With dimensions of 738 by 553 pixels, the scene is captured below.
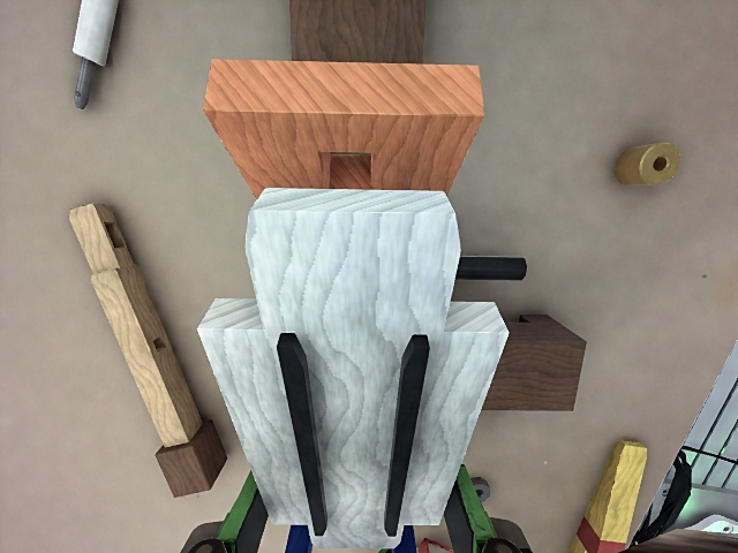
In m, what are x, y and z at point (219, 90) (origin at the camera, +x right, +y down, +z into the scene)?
(-0.036, -0.045, 0.081)

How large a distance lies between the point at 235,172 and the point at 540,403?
26.4 centimetres

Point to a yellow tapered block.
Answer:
[614,517]

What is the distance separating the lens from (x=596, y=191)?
238 millimetres

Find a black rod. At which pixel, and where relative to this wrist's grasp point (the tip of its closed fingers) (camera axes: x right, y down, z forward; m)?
(473, 269), offset (0.072, -0.098, 0.054)

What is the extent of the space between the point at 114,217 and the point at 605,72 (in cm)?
35.3

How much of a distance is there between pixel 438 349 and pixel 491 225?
18.4cm

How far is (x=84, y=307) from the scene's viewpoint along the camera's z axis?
25.5 centimetres

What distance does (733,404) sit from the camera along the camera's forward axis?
441 millimetres

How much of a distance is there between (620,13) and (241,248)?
296 millimetres

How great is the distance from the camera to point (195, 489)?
0.255 meters

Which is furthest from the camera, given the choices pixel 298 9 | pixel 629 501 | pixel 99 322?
pixel 629 501

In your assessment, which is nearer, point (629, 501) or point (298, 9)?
point (298, 9)

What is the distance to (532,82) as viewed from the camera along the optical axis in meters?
0.220

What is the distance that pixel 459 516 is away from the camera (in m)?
0.124

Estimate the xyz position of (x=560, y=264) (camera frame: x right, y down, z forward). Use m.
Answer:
(0.146, -0.009, 0.251)

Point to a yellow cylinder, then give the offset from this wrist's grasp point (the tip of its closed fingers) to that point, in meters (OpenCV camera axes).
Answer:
(652,168), offset (0.186, -0.162, 0.053)

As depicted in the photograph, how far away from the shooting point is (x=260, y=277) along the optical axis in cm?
7.1

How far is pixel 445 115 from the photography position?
0.080m

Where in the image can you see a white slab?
[358, 340]

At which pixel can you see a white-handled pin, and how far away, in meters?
[87, 32], 0.196 meters

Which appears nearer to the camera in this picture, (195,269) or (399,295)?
(399,295)
